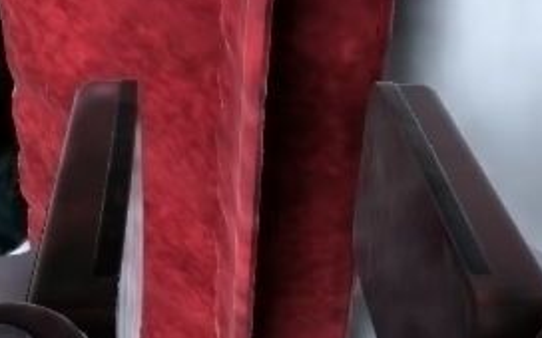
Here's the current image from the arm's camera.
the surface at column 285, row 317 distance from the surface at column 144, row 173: 0.037 m.
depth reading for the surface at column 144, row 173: 0.165 m.
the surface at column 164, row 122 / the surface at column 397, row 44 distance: 0.042 m.
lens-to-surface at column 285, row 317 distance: 0.171 m.
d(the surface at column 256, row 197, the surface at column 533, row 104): 0.047 m.
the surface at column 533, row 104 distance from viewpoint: 0.147 m.
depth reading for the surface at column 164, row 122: 0.153 m.
